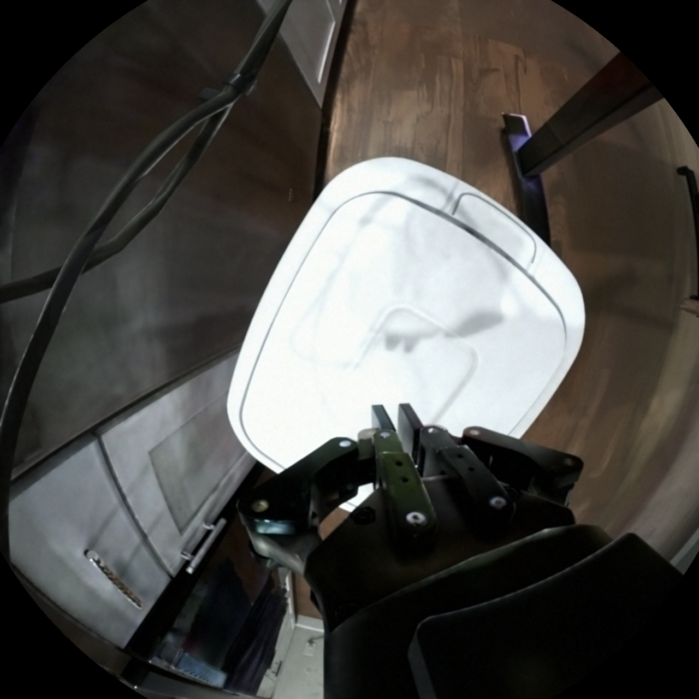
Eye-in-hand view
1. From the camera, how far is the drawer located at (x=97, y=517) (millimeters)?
166 millimeters from the camera.
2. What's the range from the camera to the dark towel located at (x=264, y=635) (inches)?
About 15.2 inches.
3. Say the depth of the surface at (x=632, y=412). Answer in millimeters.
741 millimeters.
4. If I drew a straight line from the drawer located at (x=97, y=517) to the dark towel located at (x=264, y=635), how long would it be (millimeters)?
Somewhere around 553 millimeters.
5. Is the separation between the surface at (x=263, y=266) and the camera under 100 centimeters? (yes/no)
Yes.
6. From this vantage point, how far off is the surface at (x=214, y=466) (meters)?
About 0.431 meters from the camera.
